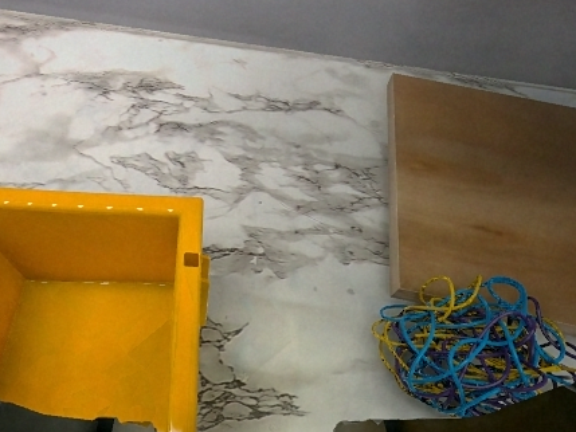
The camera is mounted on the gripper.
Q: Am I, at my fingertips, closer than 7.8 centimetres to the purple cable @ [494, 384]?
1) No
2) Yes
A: 1) No
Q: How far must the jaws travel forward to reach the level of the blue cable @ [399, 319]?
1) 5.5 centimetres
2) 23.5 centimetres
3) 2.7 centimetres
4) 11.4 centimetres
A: 4) 11.4 centimetres
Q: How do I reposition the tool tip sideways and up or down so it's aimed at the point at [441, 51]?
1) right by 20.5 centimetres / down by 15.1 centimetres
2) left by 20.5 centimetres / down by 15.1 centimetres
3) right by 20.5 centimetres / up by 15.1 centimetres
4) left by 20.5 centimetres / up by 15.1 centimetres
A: 3) right by 20.5 centimetres / up by 15.1 centimetres
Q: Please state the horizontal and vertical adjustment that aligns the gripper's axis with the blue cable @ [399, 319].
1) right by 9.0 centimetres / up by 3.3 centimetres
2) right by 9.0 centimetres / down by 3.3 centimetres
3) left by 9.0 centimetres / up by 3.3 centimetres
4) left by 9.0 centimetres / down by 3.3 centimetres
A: 2) right by 9.0 centimetres / down by 3.3 centimetres
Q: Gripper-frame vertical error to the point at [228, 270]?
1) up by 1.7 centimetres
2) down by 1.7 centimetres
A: 2) down by 1.7 centimetres
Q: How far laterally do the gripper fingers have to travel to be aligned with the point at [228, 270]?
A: Left by 0.8 centimetres
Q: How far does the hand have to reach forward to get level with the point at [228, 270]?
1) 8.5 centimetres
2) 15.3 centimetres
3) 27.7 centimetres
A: 2) 15.3 centimetres
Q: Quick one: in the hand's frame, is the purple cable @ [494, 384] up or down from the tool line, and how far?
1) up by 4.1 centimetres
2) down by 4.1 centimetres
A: 2) down by 4.1 centimetres
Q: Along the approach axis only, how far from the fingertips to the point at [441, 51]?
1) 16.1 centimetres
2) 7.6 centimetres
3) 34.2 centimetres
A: 3) 34.2 centimetres
